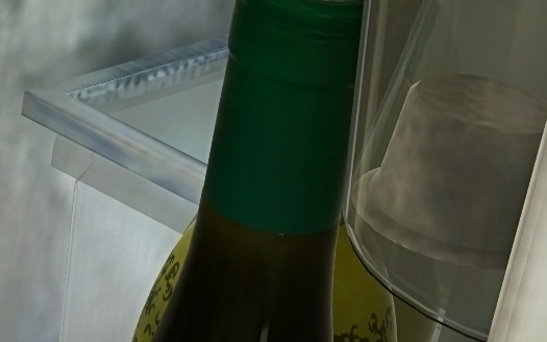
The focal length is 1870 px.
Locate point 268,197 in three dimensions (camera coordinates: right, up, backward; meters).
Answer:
(-0.001, -0.005, -0.358)

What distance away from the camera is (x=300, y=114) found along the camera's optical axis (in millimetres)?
352

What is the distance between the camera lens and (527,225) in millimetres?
271

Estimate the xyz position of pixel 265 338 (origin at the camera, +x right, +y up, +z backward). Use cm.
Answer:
(-0.2, -3.3, -36.8)

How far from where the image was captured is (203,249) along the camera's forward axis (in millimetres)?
369

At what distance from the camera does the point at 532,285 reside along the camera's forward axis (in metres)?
0.273

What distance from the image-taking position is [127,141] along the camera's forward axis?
1.071 meters

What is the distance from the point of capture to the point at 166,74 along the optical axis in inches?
46.98

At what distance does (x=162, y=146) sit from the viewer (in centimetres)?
107.3

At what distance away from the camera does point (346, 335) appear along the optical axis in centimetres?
44.9

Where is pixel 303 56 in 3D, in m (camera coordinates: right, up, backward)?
(0.006, 0.021, -0.346)

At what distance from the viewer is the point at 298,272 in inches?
14.41
